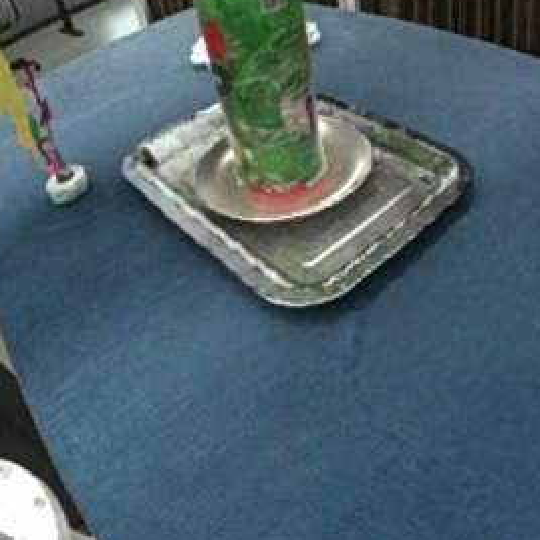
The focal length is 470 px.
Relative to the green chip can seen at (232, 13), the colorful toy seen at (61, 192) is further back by 14.2 centimeters.
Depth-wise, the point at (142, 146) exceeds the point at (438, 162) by 7.7 centimeters.
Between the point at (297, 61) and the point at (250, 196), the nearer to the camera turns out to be the point at (297, 61).
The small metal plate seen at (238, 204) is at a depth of 34.1 centimeters.
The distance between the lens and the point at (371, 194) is 32.6 centimeters.
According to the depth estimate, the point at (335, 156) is 36.2 centimeters from the camera.
